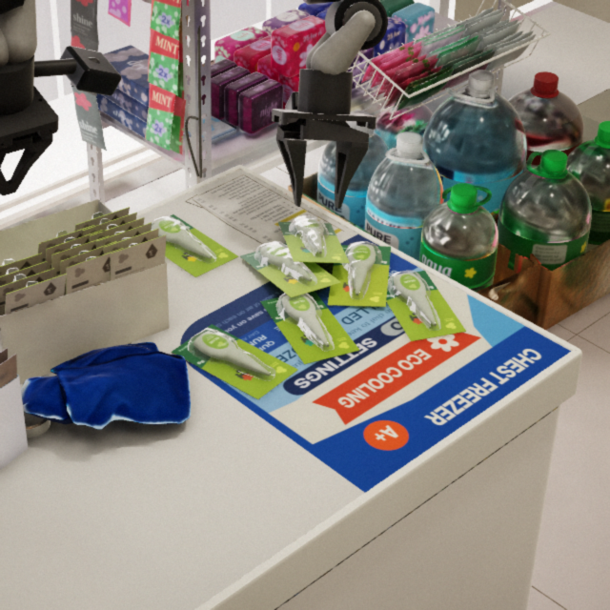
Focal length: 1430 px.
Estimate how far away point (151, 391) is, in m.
1.322
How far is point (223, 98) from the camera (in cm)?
294.9
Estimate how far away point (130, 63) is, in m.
2.925
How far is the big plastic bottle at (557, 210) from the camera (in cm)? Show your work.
True size: about 18.0 cm
Opposite edges: (499, 210), (591, 210)
Size in the image = 591 - 499 = 92 px
Distance = focal length * true size / size in the image = 1430 * 18.0 / 92 = 279.8 cm
